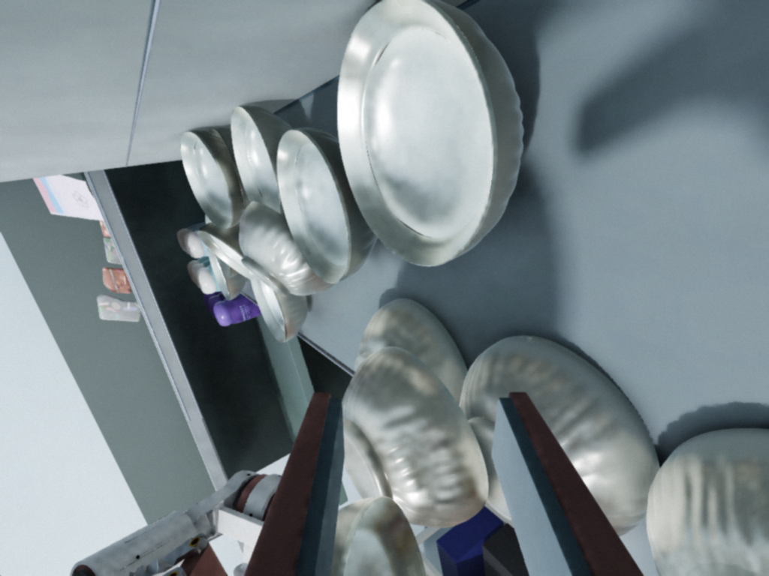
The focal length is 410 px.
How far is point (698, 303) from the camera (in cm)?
15.5
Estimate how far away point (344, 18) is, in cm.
19.1
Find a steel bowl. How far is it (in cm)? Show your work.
Location: (409, 445)
Edge pixels: (363, 360), (447, 527)
Size in pixels = sqrt((447 - 363)^2 + (527 - 360)^2) = 187 px
Real size: about 10.6 cm
Distance from the camera = focal length * real size / size in pixels = 410 * 10.6 / 187 = 23.2 cm
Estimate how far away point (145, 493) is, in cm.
140.1
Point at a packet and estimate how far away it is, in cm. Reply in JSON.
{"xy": [120, 308], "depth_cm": 102.8}
